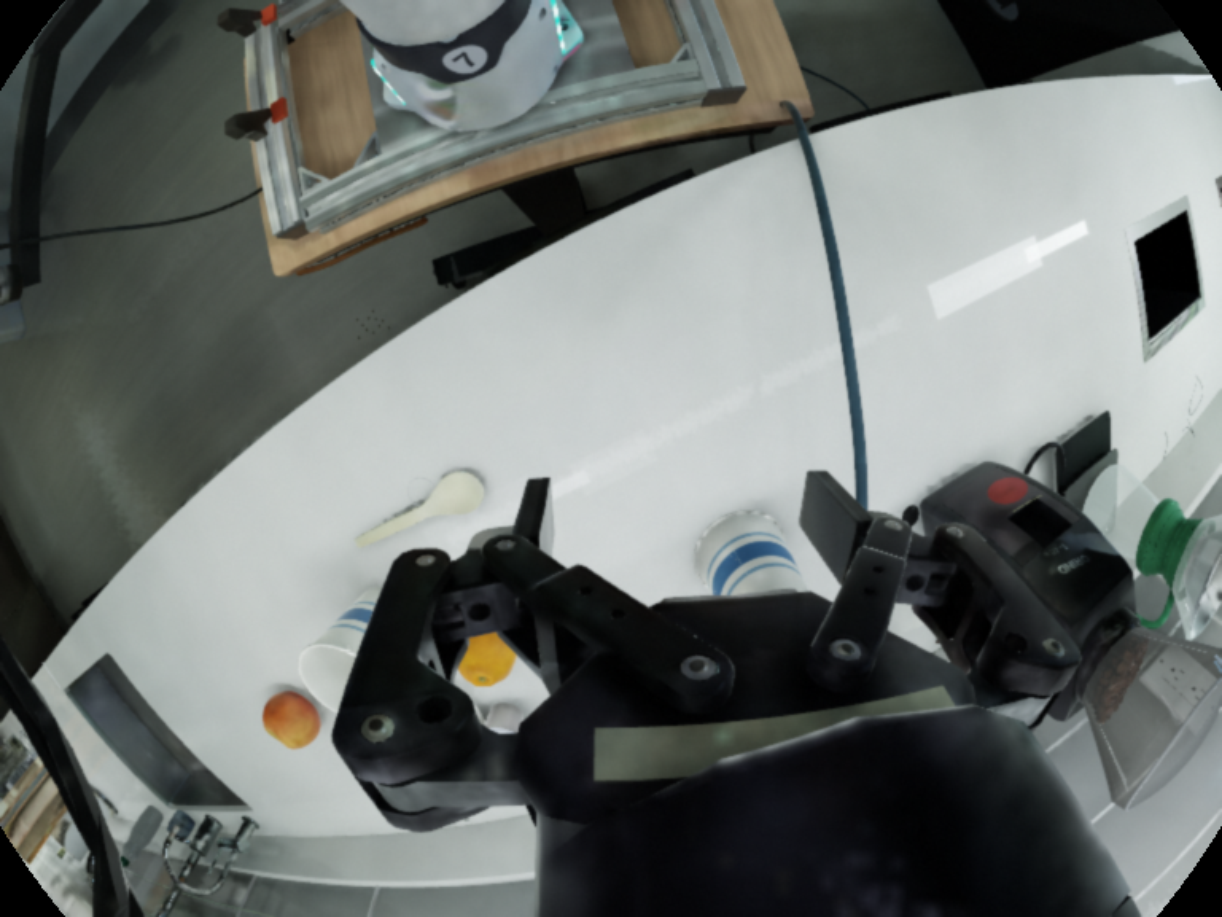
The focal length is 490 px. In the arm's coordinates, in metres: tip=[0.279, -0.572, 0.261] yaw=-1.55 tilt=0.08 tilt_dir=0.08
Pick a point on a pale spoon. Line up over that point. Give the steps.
Pale spoon: pixel (468, 492)
Where the gripper would land: (632, 383)
Gap right in the image ≈ -0.140 m
Gap up in the image ≈ -0.088 m
Image right, in the arm's axes = (cos(yaw), sin(yaw)) = (cos(-1.55), sin(-1.55)) = (0.021, -1.000)
Image up, in the arm's axes = (-sin(yaw), cos(yaw)) = (1.000, 0.021)
Move = gap right · image right + gap up · image up = -0.140 · (0.021, -1.000) + (-0.088) · (1.000, 0.021) = (-0.091, 0.138) m
Goal = tip + move = (0.279, -0.572) + (-0.091, 0.138) = (0.188, -0.434) m
Length of the move = √((-0.091)² + 0.138²) = 0.165 m
Lined up before the move (within 0.02 m)? 0.165 ≥ 0.02, so no
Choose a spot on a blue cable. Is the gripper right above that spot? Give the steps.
Blue cable: pixel (842, 308)
Where the gripper would land: (632, 383)
Gap right in the image ≈ 0.128 m
Gap up in the image ≈ 0.064 m
Image right, in the arm's axes = (cos(yaw), sin(yaw)) = (cos(-1.55), sin(-1.55)) = (0.021, -1.000)
Image up, in the arm's axes = (-sin(yaw), cos(yaw)) = (1.000, 0.021)
Move = gap right · image right + gap up · image up = 0.128 · (0.021, -1.000) + 0.064 · (1.000, 0.021) = (0.067, -0.127) m
Goal = tip + move = (0.279, -0.572) + (0.067, -0.127) = (0.346, -0.699) m
Length of the move = √(0.067² + (-0.127)²) = 0.144 m
Lined up (within 0.02 m)? 0.144 ≥ 0.02, so no
